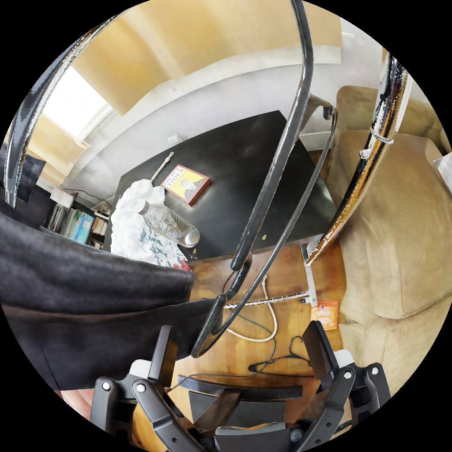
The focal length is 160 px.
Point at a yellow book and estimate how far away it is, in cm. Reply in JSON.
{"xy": [190, 184], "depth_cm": 51.0}
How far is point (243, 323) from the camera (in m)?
0.714
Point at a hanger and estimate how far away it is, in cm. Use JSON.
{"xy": [253, 368], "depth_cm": 59.3}
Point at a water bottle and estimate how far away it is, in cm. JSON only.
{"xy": [166, 219], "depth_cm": 31.4}
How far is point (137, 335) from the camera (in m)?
0.088
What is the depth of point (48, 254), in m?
0.063
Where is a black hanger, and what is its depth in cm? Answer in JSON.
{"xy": [302, 100], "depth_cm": 6.2}
